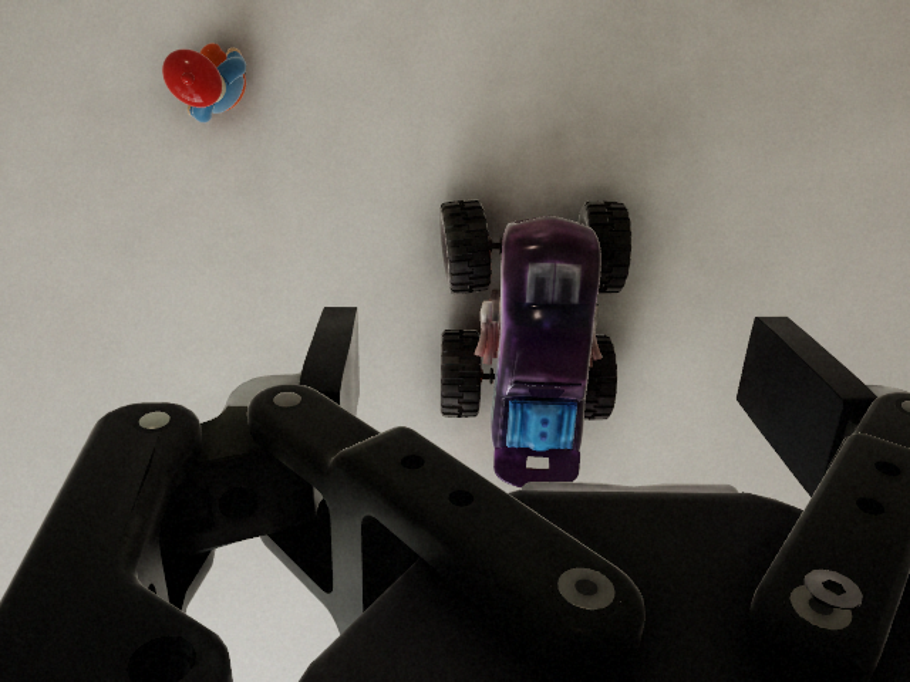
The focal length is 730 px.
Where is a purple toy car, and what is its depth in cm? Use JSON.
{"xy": [566, 350], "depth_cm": 18.8}
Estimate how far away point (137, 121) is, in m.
0.212
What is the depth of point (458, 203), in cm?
20.6
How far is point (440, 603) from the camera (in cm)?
7.8
